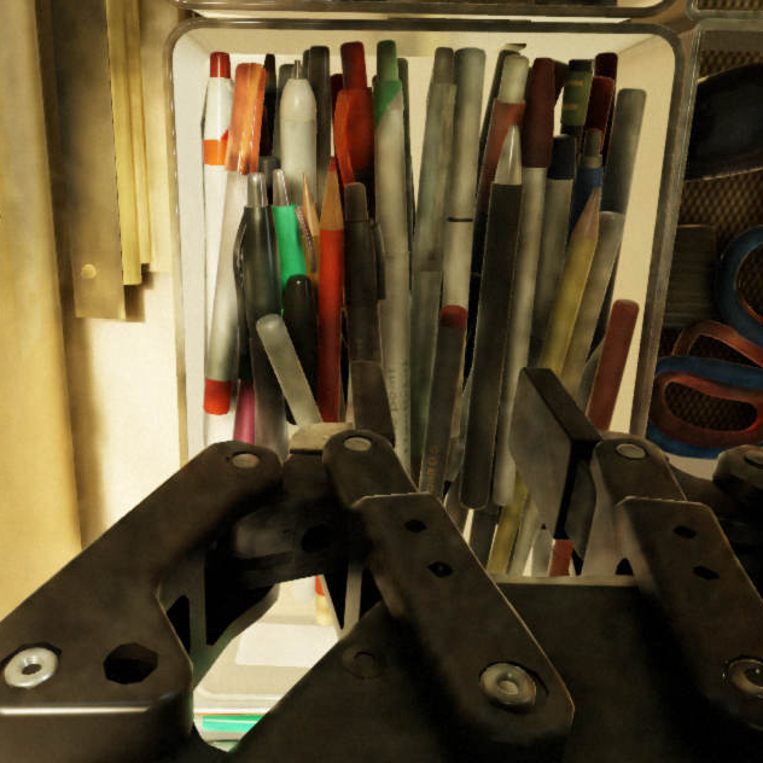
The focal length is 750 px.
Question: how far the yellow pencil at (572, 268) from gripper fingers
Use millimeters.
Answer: Roughly 95 millimeters.

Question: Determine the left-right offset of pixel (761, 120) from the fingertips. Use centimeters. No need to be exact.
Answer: Right by 11 centimeters.

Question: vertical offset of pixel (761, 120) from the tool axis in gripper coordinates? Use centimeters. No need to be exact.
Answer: Up by 5 centimeters.

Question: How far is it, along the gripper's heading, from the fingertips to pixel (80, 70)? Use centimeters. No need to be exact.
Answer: Roughly 11 centimeters.

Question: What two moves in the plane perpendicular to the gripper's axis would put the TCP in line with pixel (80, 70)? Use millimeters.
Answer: Left by 104 millimeters, up by 68 millimeters.

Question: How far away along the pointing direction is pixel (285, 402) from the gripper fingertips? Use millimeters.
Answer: Roughly 77 millimeters.

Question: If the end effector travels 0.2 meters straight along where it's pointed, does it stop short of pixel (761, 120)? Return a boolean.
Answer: False

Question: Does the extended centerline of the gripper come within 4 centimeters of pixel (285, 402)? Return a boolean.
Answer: False

